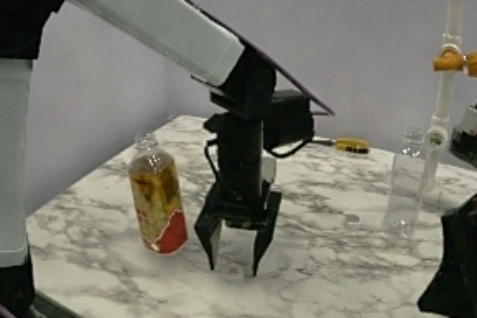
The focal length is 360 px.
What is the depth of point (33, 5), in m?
0.205
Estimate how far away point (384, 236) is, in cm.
58.3
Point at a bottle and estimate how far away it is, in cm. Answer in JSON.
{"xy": [165, 226], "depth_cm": 50.1}
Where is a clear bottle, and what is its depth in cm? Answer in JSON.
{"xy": [408, 172], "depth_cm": 50.7}
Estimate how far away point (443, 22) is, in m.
0.684
